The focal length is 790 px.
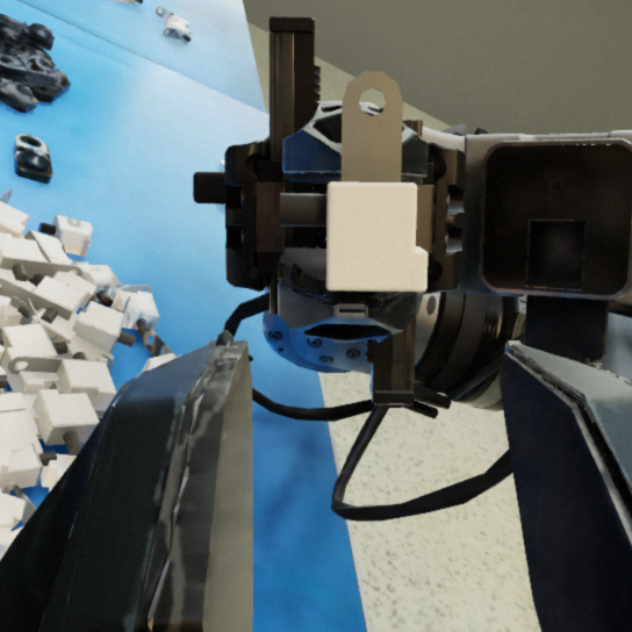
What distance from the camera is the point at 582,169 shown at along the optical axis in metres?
0.205

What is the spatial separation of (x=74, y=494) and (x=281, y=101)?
0.492 feet

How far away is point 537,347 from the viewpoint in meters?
0.230

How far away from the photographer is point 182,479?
0.207 ft

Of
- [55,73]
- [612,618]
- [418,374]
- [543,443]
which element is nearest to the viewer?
[612,618]

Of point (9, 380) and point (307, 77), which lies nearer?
point (307, 77)

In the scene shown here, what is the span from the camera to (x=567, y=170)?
20.7 centimetres

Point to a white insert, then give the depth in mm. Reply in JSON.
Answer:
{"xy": [358, 205], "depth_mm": 122}

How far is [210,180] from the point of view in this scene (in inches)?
9.63

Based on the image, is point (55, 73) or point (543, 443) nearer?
point (543, 443)

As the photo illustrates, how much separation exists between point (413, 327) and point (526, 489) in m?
0.123

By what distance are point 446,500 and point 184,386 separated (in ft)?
0.596

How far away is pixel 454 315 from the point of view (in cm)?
33.3

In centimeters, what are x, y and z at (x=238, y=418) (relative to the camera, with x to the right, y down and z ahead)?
(-0.8, 1.1, 8.4)

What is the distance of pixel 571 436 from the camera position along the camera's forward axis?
0.238 feet

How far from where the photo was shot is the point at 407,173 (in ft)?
0.463

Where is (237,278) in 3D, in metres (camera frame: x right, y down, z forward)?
(-0.020, -0.010, 0.204)

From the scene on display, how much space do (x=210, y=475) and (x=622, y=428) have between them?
0.036 m
